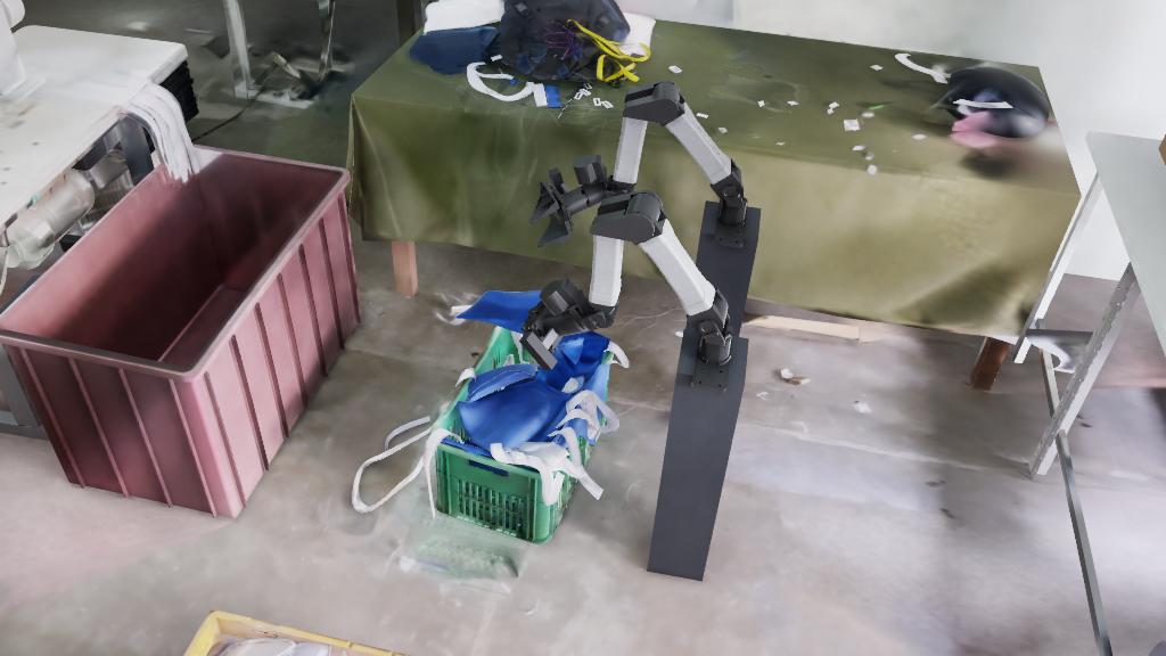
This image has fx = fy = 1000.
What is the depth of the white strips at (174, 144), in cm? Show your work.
Real size ≈ 28.5 cm
Edge pixels: (139, 93), (197, 178)
Size in pixels = √((197 − 139)² + (178 − 93)²) = 103 px
Depth = focal length × real size / size in pixels = 1000 × 28.5 / 103 = 276.7 cm
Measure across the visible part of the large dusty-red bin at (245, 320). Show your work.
Real size ≈ 102.5 cm
Edge pixels: (78, 483), (279, 158)
Size in pixels = √((279 − 78)² + (483 − 158)²) = 382 px
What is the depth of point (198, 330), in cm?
307.7
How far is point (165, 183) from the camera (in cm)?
282.4
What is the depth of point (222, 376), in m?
2.365
